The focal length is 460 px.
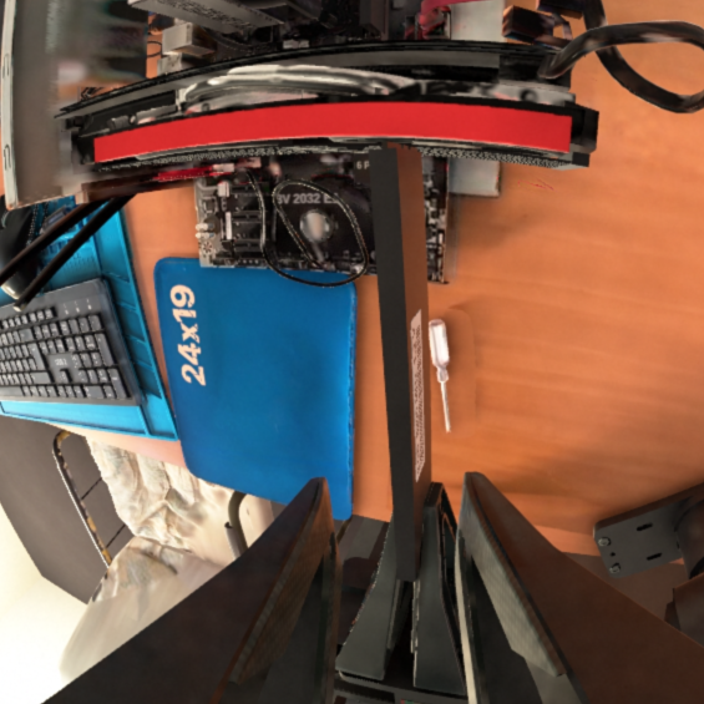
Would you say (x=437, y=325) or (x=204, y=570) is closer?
(x=437, y=325)

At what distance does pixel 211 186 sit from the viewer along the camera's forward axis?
32.1 centimetres

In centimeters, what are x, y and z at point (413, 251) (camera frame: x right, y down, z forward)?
(1.5, -2.5, 11.0)

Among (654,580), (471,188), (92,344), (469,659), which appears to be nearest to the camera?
(469,659)

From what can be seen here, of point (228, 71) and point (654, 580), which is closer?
point (228, 71)

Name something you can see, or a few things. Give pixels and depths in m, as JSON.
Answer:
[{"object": "black keyboard", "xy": [47, 333], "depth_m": 0.440}, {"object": "red sata cable", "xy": [432, 1], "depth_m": 0.194}, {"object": "black ram module", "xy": [398, 238], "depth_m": 0.100}]

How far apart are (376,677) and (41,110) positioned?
0.32m

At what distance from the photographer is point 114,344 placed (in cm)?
41.4

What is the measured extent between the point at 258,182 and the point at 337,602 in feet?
0.92

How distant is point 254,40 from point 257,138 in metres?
0.18

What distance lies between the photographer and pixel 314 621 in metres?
0.08

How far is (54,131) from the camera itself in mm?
204

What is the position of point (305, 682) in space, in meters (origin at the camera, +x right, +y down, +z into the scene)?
(-0.009, 0.061, 0.070)

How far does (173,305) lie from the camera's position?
0.39m

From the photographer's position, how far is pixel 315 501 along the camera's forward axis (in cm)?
8.3

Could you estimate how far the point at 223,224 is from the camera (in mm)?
330

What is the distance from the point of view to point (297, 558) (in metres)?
0.06

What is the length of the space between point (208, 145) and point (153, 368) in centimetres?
30.4
